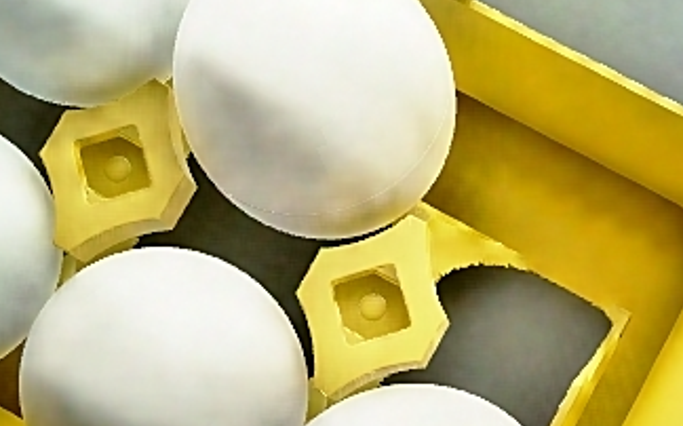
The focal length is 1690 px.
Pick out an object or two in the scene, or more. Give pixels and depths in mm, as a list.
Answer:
- white egg [281, 24]: 225 mm

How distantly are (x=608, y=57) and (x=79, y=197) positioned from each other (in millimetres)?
90

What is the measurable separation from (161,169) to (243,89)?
2.6cm

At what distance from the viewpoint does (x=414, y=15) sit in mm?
239

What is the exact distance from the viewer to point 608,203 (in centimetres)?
27.2

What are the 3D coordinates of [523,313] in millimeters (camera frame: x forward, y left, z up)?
(273, -29, -16)

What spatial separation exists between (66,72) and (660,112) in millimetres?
86

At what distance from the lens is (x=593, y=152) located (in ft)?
0.890

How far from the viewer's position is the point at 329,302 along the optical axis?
0.796 feet

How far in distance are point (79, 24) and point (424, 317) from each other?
0.208ft

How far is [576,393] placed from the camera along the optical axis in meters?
0.257

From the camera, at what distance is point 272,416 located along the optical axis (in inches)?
9.11

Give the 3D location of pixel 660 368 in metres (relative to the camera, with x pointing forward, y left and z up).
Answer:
(0.262, -0.050, -0.024)

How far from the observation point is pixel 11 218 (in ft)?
0.784

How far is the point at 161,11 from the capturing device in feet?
0.800
